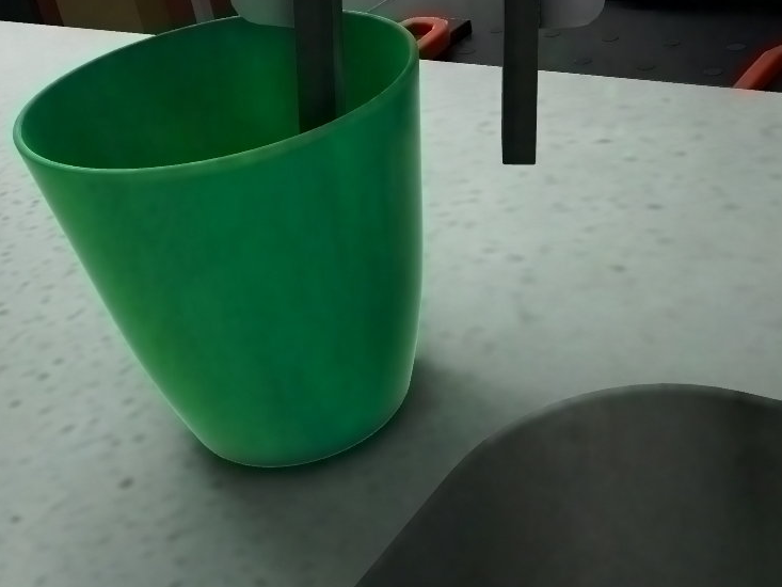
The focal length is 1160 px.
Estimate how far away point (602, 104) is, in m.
0.39
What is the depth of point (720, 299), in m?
0.28
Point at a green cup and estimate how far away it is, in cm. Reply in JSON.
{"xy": [259, 296], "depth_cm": 21.0}
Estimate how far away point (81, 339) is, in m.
0.30
